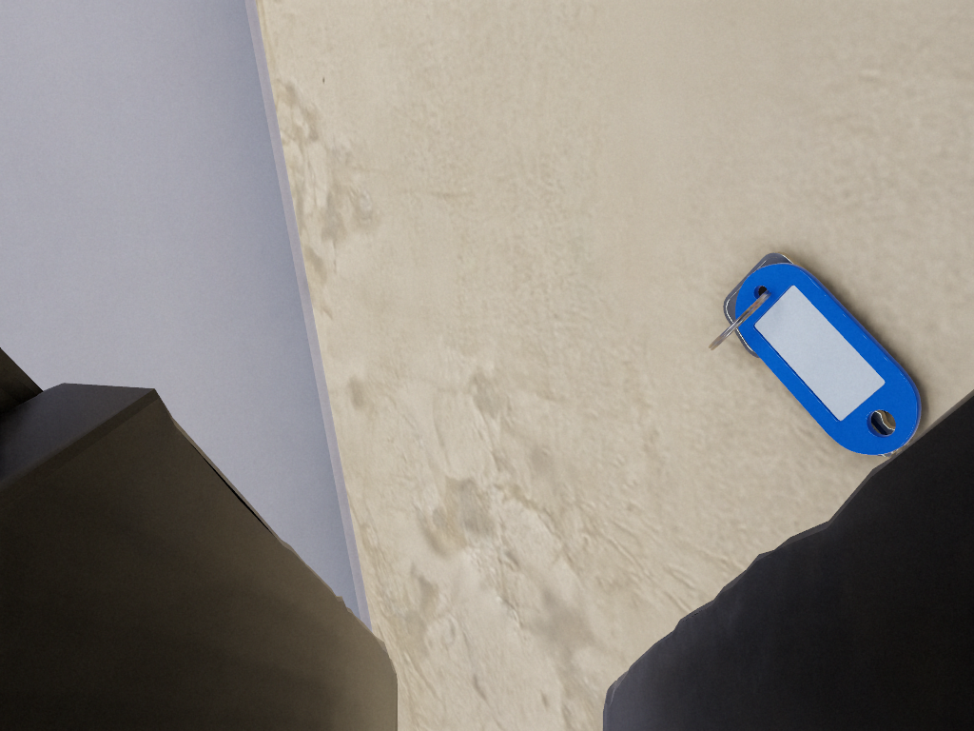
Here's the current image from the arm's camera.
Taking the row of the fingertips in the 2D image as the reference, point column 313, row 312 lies above it.
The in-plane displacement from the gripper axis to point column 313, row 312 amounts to 7.1 centimeters to the left and 4.0 centimeters down.
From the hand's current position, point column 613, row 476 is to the right.
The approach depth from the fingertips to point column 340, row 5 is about 27.1 centimeters.
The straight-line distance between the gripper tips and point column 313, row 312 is 30.5 centimeters.
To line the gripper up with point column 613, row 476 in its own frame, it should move 3.7 centimeters to the right and 6.0 centimeters down.
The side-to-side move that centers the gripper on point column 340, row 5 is 5.1 centimeters to the left.
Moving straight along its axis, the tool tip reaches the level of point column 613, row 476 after 17.3 centimeters.
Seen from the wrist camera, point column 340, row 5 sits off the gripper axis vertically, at 7.6 centimeters up.
